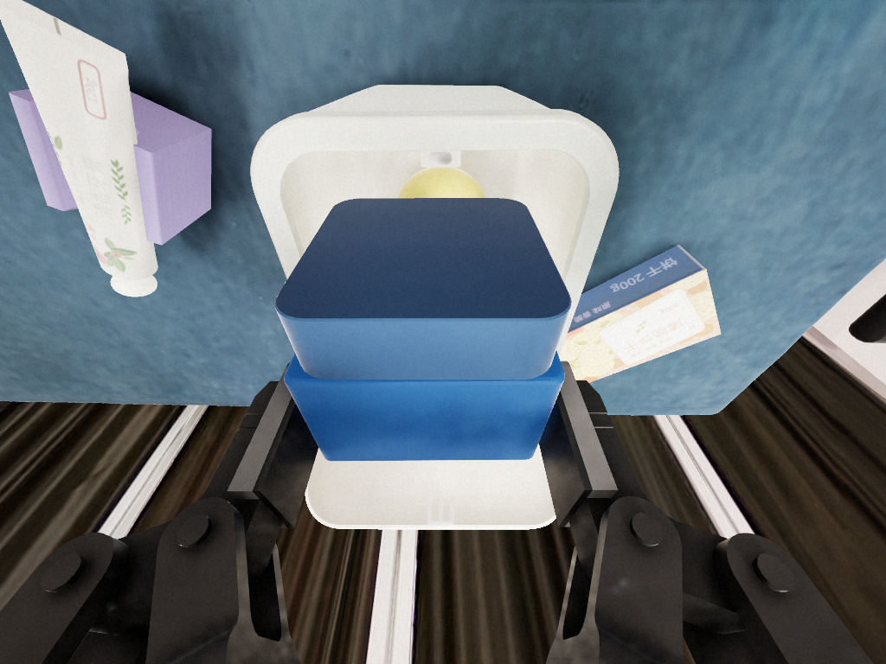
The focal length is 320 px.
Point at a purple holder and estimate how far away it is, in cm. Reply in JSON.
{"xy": [167, 185], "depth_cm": 23.1}
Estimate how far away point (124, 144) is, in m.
0.201
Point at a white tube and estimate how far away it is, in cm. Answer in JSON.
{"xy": [77, 111], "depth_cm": 18.7}
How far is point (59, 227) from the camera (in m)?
0.315
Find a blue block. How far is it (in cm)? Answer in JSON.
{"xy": [447, 321], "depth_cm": 6.1}
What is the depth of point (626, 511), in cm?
6.1
